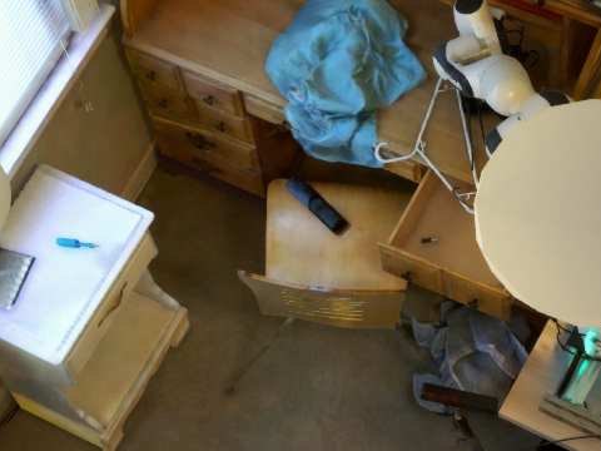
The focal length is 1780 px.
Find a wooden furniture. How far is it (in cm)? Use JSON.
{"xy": [194, 83], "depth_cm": 476.8}
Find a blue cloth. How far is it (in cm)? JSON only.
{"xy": [341, 70], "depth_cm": 458.2}
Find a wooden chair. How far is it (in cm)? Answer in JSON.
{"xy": [331, 266], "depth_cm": 478.2}
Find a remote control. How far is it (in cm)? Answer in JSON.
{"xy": [312, 204], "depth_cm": 483.6}
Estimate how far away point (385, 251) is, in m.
4.44
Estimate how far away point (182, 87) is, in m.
4.85
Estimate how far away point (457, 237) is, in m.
4.55
